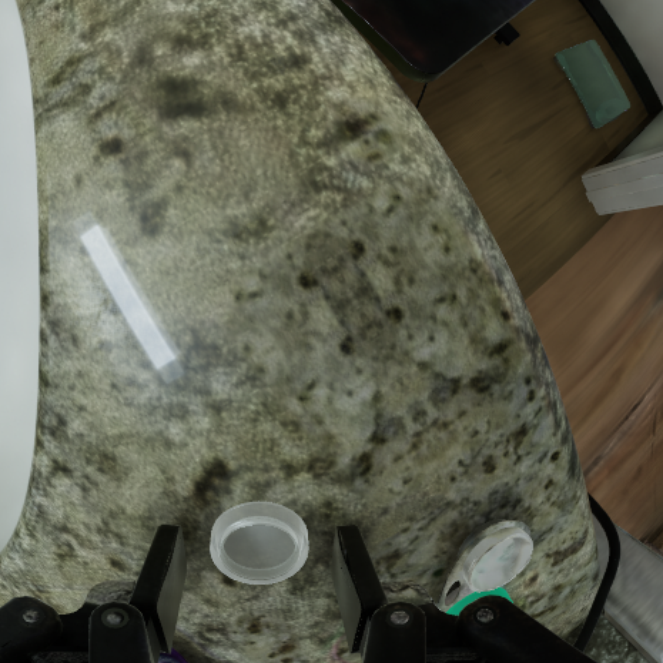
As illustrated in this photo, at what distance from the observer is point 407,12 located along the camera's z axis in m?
0.209

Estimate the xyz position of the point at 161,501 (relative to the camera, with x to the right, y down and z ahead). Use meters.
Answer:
(-0.051, 0.056, 0.112)

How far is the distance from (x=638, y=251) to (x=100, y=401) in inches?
64.60

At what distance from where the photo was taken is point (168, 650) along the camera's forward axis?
7.4 cm

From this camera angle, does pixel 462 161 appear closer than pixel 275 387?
No

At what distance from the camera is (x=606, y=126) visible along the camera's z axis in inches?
41.84

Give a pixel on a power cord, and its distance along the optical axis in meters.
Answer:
[599,516], 0.188 meters

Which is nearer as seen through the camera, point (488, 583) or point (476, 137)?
point (488, 583)

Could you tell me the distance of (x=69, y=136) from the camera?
0.293 ft

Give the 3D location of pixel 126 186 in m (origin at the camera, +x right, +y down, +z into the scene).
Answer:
(-0.057, -0.040, 0.095)

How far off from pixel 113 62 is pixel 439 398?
14.7 cm

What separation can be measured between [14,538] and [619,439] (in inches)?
69.43

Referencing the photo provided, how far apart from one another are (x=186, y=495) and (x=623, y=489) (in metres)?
1.933

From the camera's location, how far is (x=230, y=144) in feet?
0.325

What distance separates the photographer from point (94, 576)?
11.3 centimetres

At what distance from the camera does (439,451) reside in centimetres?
12.5

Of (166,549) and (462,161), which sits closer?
(166,549)

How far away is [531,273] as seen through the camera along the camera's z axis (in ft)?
3.488
